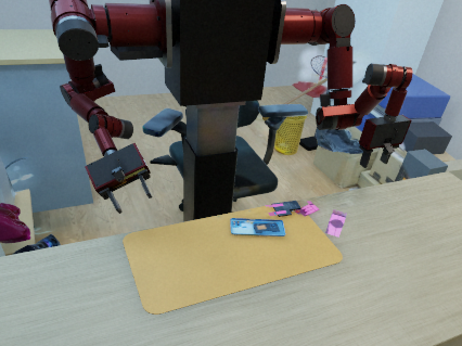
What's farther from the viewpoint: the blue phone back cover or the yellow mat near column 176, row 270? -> the blue phone back cover
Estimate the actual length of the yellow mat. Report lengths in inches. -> about 22.4 inches
